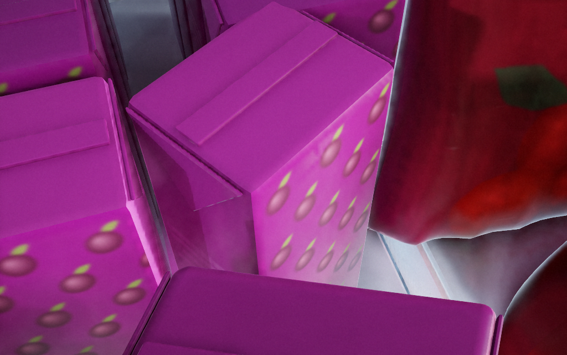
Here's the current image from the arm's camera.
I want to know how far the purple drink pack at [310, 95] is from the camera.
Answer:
roughly 132mm
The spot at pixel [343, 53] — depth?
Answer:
roughly 139mm
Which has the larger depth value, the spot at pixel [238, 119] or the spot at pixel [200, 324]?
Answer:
the spot at pixel [238, 119]
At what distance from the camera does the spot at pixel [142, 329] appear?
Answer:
roughly 102mm
